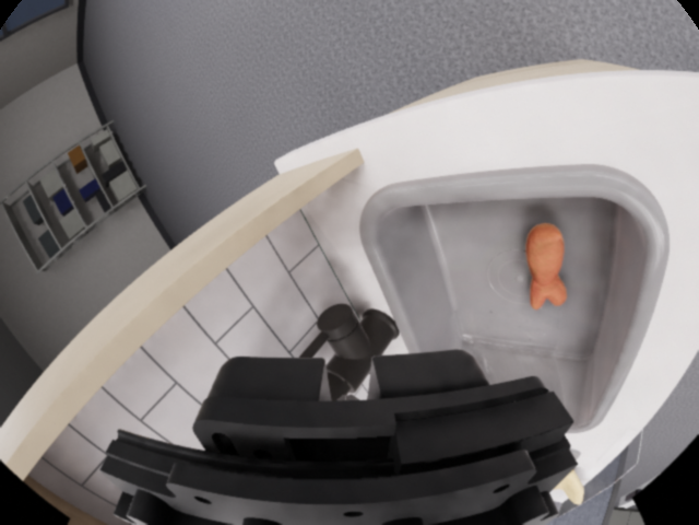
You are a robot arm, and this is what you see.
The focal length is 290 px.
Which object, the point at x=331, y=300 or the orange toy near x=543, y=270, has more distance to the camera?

point at x=331, y=300

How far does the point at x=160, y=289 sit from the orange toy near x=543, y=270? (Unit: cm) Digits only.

21.2

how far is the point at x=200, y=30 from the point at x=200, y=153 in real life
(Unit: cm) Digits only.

81.9

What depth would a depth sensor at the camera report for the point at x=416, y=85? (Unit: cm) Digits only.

66.8

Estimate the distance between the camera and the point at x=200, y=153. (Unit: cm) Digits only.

158.2

